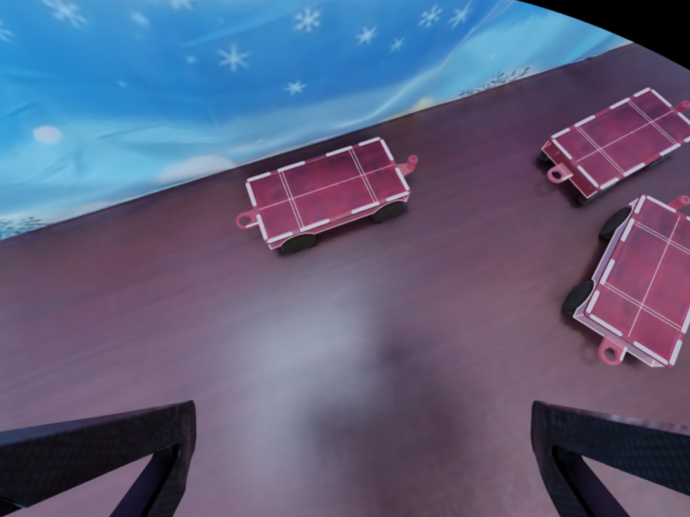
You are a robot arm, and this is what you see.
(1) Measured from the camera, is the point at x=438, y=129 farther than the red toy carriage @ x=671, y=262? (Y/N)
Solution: Y
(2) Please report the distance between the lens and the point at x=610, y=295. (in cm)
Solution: Depth: 27.2 cm.
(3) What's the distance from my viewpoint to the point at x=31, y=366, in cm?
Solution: 29.7 cm.
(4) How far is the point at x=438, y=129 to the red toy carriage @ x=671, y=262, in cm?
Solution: I'd say 26.7 cm.
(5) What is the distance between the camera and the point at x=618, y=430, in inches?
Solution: It's about 2.3 in away.
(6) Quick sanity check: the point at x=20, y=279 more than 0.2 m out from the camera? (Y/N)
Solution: Y
